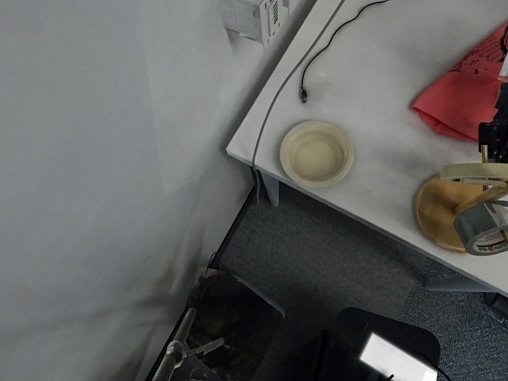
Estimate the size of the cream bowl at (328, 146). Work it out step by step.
True span ≈ 15.9 cm
Edge pixels: (279, 154), (354, 154)
Span in the image = 354 − 279 = 75 px
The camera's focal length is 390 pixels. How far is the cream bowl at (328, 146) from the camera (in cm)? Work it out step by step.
Distance from the camera = focal length × true span ÷ span in the image = 390 × 15.9 ÷ 75 = 82.7 cm
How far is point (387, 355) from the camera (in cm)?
104.5
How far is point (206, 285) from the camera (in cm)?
114.1
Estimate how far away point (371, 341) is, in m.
1.06
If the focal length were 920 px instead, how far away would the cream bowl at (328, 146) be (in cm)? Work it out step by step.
Distance from the camera = focal length × true span ÷ span in the image = 920 × 15.9 ÷ 75 = 195.0 cm
